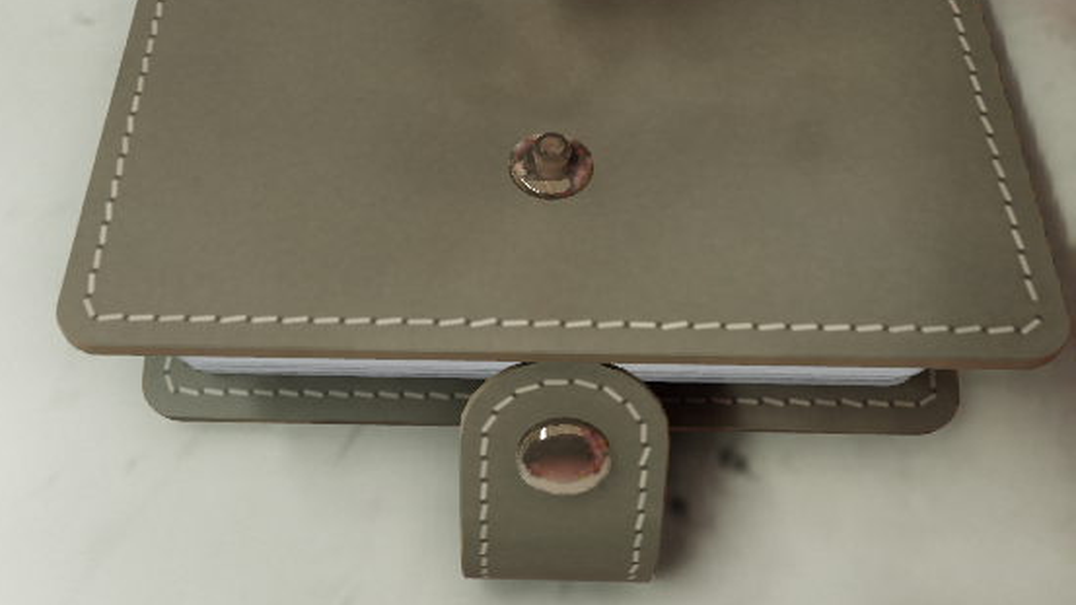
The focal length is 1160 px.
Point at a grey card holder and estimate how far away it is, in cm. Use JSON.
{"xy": [615, 86], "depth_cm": 13.5}
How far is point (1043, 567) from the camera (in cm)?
14.3
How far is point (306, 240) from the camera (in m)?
0.125
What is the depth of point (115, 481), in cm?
15.1
